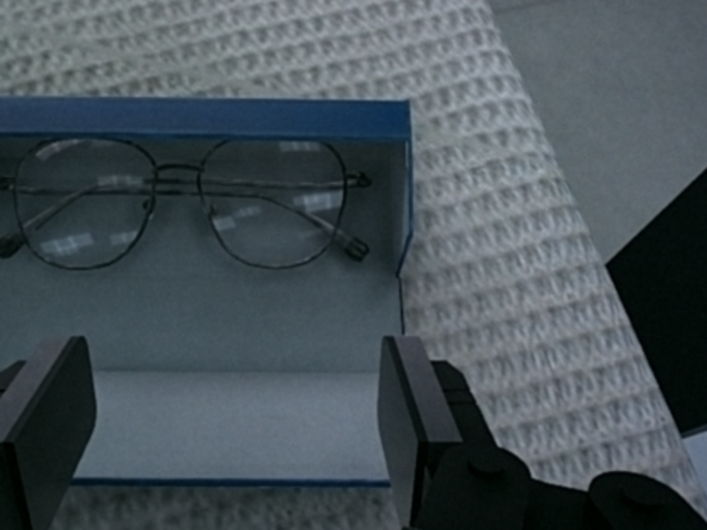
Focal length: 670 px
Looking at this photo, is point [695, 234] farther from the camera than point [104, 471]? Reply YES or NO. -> YES
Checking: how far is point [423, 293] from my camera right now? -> It's 239 mm away.
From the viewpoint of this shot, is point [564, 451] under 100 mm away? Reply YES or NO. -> NO
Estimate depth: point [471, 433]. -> It's 107 mm away.
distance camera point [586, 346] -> Point [586, 346] sits about 237 mm away.
